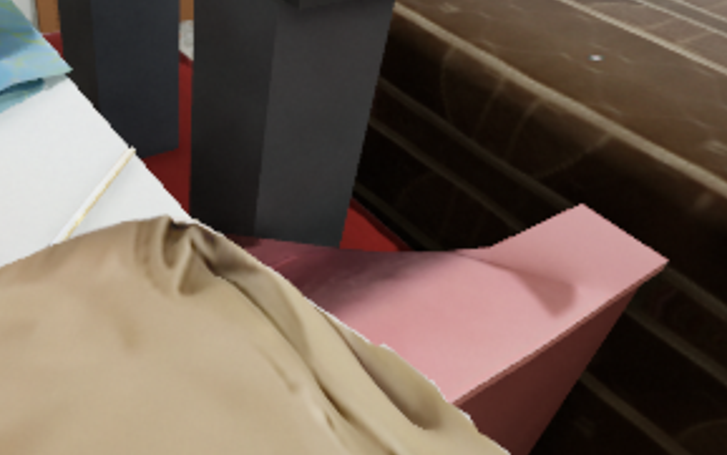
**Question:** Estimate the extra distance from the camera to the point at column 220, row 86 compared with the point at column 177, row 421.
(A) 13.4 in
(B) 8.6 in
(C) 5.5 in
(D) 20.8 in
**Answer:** (D)

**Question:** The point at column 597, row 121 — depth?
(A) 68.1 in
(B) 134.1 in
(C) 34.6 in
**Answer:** (C)

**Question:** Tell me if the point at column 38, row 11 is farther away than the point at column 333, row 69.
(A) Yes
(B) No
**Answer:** (A)

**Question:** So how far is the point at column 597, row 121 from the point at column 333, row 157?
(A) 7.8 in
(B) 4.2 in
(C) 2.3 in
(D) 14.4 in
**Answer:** (D)

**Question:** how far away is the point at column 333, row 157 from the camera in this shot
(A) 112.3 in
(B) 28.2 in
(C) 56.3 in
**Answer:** (B)

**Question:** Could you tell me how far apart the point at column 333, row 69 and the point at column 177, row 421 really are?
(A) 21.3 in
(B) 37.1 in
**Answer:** (A)

